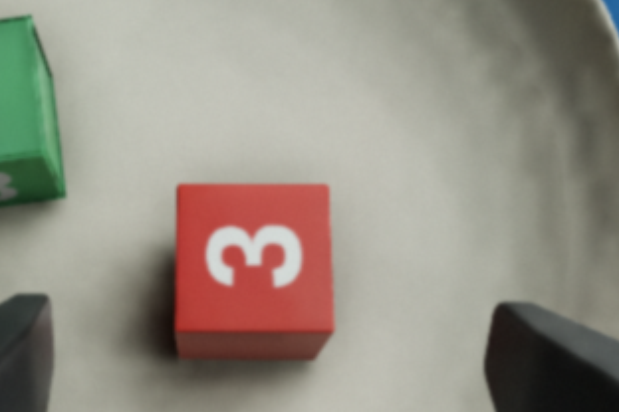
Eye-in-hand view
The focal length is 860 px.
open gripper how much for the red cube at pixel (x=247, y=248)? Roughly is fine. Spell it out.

Three centimetres

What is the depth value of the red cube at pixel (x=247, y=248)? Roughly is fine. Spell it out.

Sixteen centimetres

